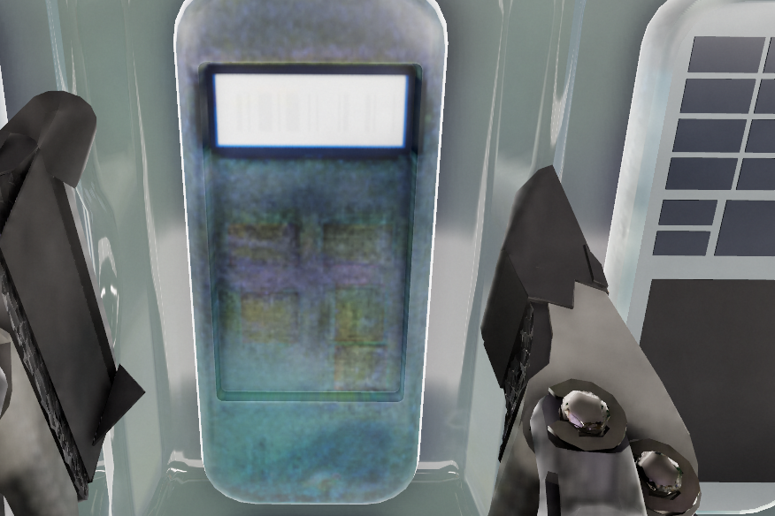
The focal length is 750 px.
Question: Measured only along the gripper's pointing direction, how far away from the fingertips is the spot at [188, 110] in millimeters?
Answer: Approximately 21 mm.

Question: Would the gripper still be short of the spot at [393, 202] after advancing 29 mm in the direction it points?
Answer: no

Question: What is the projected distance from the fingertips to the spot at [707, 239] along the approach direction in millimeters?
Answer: The spot at [707, 239]: 10 mm.

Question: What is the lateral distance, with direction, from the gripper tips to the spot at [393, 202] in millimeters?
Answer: Should be 18 mm right.

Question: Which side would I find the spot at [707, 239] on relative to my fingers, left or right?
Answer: right

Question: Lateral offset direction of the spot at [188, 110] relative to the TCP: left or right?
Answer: The answer is left.

